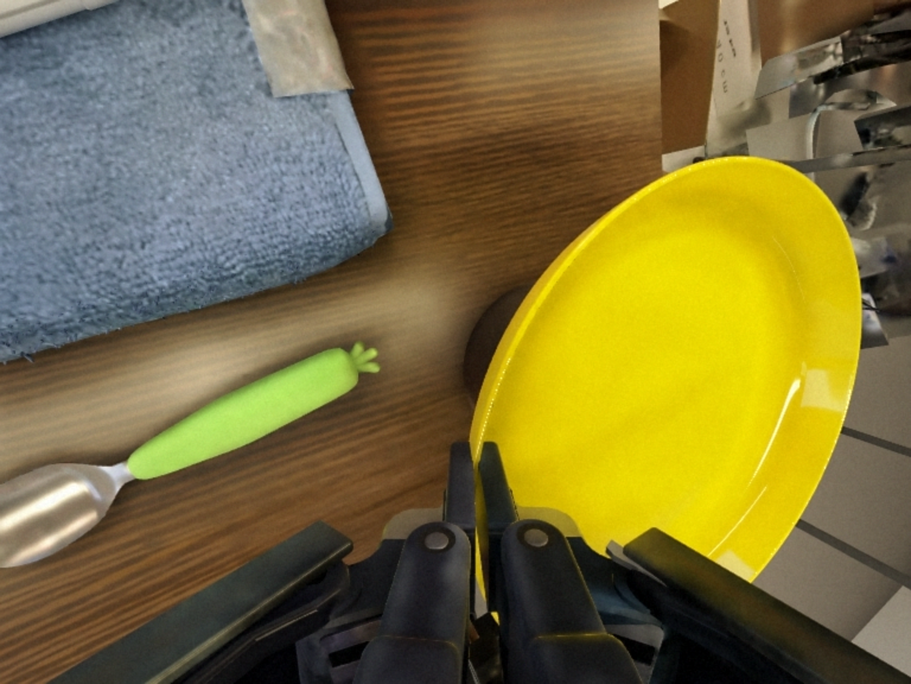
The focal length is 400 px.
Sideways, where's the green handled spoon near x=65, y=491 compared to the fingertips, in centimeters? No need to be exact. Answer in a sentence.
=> The left/right displacement of the green handled spoon near x=65, y=491 relative to the tool tip is 15 centimeters to the left.
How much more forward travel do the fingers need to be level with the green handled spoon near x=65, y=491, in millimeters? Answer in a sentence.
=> Along the tool axis, the green handled spoon near x=65, y=491 sits beyond the tool tip by 30 millimeters.
